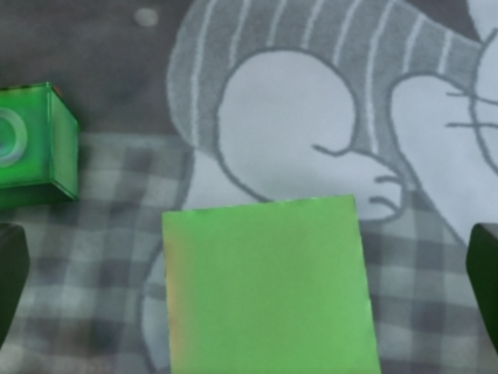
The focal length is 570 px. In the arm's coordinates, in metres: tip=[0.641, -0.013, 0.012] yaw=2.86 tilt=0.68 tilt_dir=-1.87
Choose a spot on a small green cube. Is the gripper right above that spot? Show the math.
Small green cube: pixel (28, 133)
Spot straight below the gripper: (247, 265)
Offset right in the image ≈ -0.065 m
Offset up in the image ≈ 0.042 m
Image right, in the arm's axes = (cos(yaw), sin(yaw)) = (cos(2.86), sin(2.86)) = (-0.961, 0.278)
Image up, in the arm's axes = (-sin(yaw), cos(yaw)) = (-0.278, -0.961)
Move = offset right × image right + offset up × image up = -0.065 × (-0.961, 0.278) + 0.042 × (-0.278, -0.961) = (0.051, -0.058) m
Goal = tip + move = (0.641, -0.013) + (0.051, -0.058) = (0.692, -0.071) m
Length of the move = √(0.051² + (-0.058)²) = 0.077 m
Lined up (within 0.02 m)? 0.077 ≥ 0.02, so no
